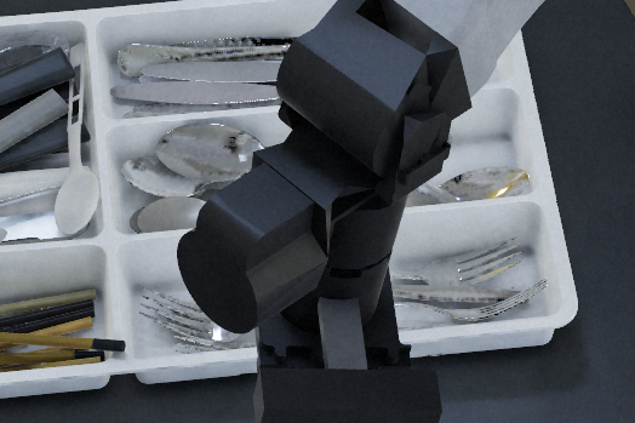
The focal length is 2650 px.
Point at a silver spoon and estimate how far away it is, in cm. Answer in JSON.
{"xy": [199, 161], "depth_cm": 169.2}
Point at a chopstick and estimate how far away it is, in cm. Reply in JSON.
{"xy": [44, 342], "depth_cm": 159.6}
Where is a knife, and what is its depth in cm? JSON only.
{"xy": [179, 93], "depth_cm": 174.4}
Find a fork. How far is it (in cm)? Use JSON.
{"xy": [440, 272], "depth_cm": 166.4}
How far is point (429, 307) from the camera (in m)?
1.634
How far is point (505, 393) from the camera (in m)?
1.618
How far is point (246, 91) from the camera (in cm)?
174.2
